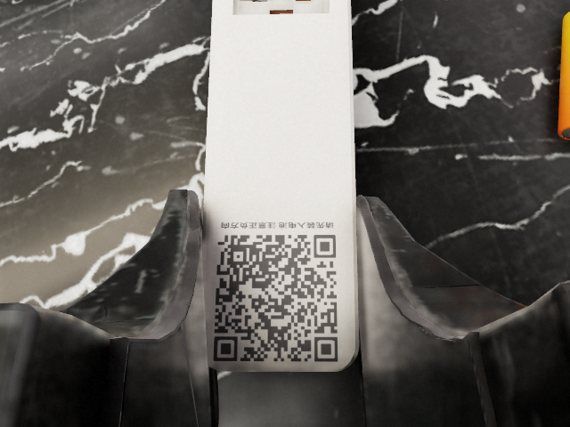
The 3D distance between the surface at (487, 20) and the surface at (118, 177) comes to 13.4 cm.
Of the surface at (108, 342) and the surface at (28, 88), the lower depth value goes to the surface at (108, 342).
From the lens, the surface at (76, 285) is about 18.0 cm away.
The z-distance from the camera to the surface at (213, 227) is 13.6 cm.
Of the surface at (205, 231) and the surface at (487, 20), the one nearer the lens is the surface at (205, 231).
From the look of it, the surface at (118, 177) is 19.1 cm from the camera.
